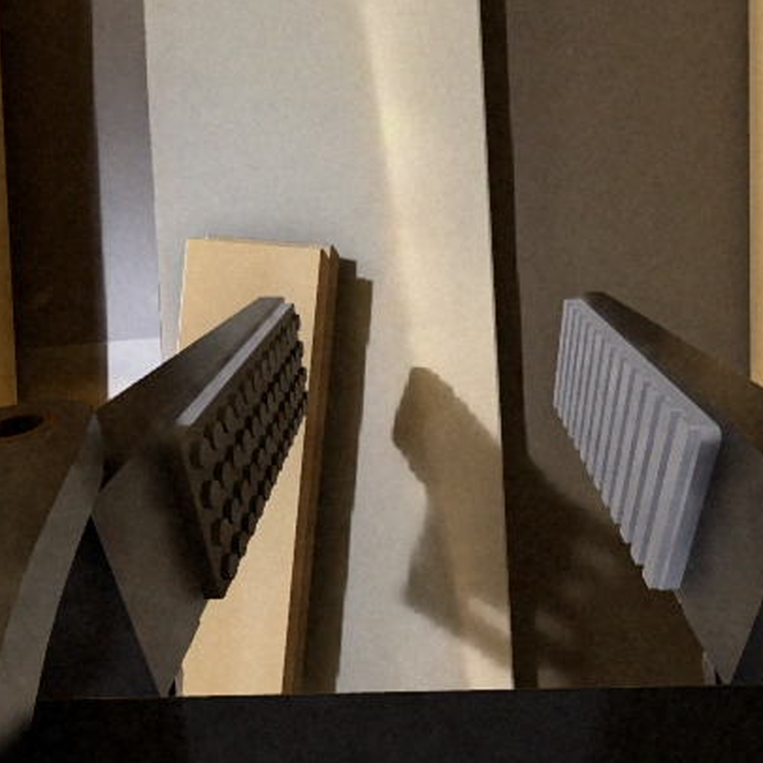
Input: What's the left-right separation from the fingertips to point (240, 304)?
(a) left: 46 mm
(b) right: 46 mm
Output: (a)
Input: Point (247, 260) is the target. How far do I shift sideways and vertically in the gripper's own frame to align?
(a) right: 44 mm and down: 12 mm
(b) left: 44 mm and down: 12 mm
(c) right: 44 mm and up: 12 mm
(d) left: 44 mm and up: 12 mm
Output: (d)
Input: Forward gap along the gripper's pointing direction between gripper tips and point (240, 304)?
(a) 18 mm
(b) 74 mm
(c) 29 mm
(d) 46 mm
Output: (c)
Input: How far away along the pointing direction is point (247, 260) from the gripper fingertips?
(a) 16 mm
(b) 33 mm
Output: (b)
